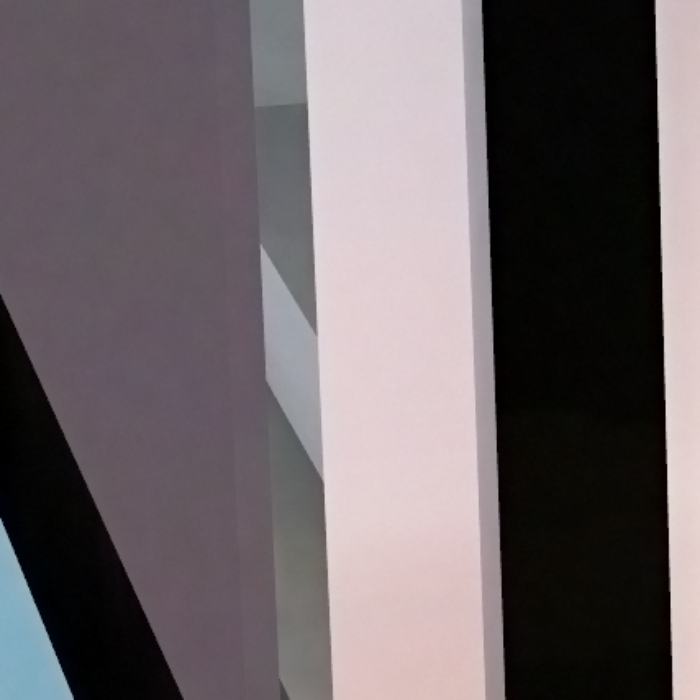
1. How much extra depth does the point at (89,582) have over the point at (651,422)?
[A] 0.29 meters
[B] 0.06 meters
[C] 0.13 meters
[D] 0.64 meters
D
2. How much extra depth does the point at (276,413) have over the point at (572,679)?
[A] 1.79 meters
[B] 0.83 meters
[C] 0.39 meters
[D] 3.86 meters
C
3. What is the depth value of the point at (525,641)?
[A] 1.93 meters
[B] 0.93 meters
[C] 0.45 meters
A
4. Please give distance of the point at (495,604) from the point at (276,413).
[A] 0.27 meters
[B] 0.39 meters
B
